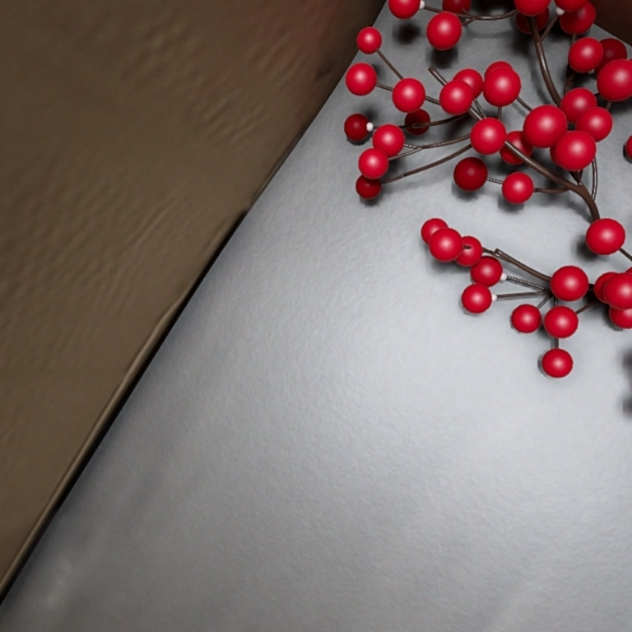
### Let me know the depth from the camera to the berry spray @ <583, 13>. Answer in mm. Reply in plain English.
It's 286 mm away.

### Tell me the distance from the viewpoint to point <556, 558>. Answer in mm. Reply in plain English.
Somewhere near 289 mm.

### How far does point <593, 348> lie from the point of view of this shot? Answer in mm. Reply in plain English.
Maybe 291 mm.

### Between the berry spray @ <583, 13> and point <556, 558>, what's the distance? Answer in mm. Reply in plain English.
About 240 mm apart.

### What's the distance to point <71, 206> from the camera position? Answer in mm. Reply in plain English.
Estimated at 224 mm.

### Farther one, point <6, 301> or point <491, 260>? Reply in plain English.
It's point <491, 260>.

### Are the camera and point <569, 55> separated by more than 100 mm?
Yep.

